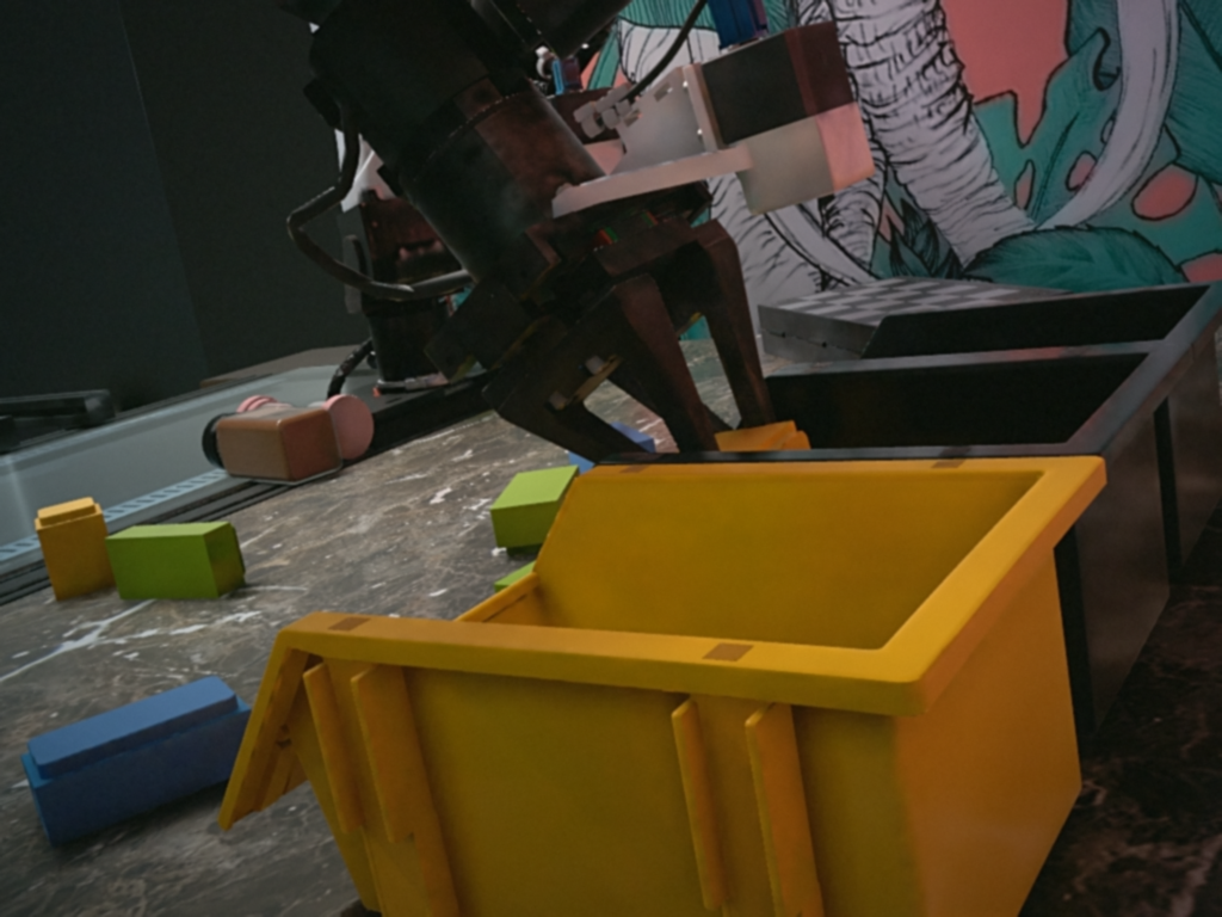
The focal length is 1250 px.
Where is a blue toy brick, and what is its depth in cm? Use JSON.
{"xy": [160, 761], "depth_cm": 37.2}
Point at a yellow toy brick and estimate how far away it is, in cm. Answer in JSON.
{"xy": [74, 561], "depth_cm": 62.7}
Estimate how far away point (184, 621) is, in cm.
55.7
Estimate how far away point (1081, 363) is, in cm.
38.3
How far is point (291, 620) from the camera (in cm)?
53.2
